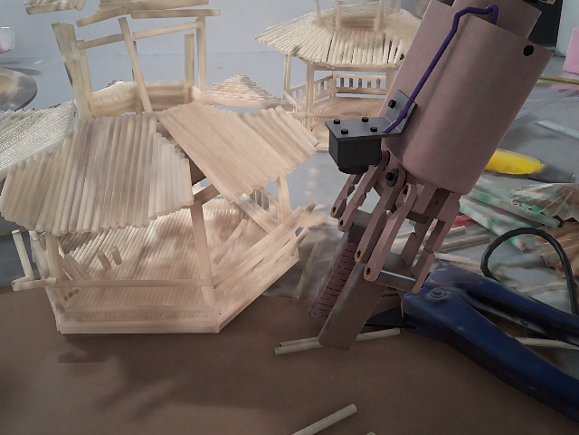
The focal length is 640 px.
Tell me how far into the scene pixel (129, 89) sits, measured from the camera.
Answer: The depth is 19.0 inches.
Tell me how far into the scene the blue cutter at (459, 329) sits, measured from the camera.
Answer: The depth is 15.6 inches.
Tell me how far into the scene the large wooden stick pagoda model at (122, 242) sits, measured from the camera.
Answer: The depth is 20.2 inches.
Tell me how far into the scene the light wooden stick at (340, 416) sits, measured from the camera.
Answer: The depth is 13.8 inches.
